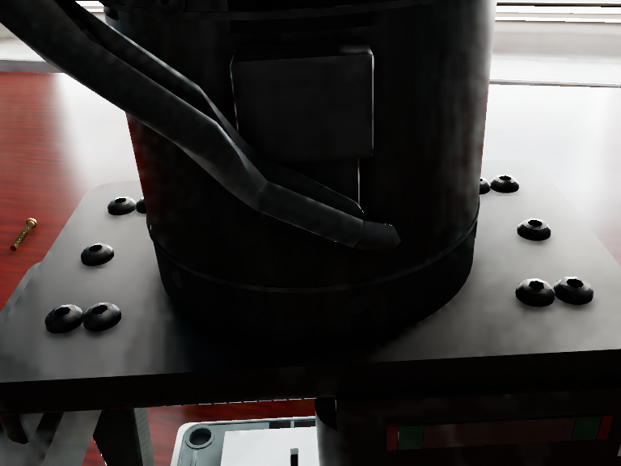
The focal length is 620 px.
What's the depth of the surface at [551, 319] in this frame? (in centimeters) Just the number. 9.4
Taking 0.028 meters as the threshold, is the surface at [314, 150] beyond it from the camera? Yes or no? Yes
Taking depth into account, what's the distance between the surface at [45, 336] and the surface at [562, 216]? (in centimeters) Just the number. 9.4
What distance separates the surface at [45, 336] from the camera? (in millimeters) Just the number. 97
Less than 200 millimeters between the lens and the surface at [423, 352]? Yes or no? Yes
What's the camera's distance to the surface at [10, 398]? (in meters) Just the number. 0.090
